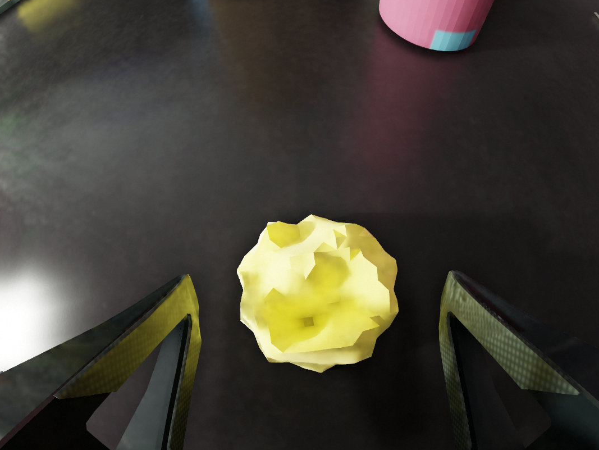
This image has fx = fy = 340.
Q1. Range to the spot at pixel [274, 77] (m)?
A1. 0.153 metres

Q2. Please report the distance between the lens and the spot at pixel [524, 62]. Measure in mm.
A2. 151 millimetres

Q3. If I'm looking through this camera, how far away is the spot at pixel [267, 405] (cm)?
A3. 11.4 centimetres

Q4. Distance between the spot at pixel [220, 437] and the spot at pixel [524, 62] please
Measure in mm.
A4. 243 millimetres

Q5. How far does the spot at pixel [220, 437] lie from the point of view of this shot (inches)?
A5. 4.4 inches

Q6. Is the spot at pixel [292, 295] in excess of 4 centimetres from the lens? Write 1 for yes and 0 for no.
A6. 1

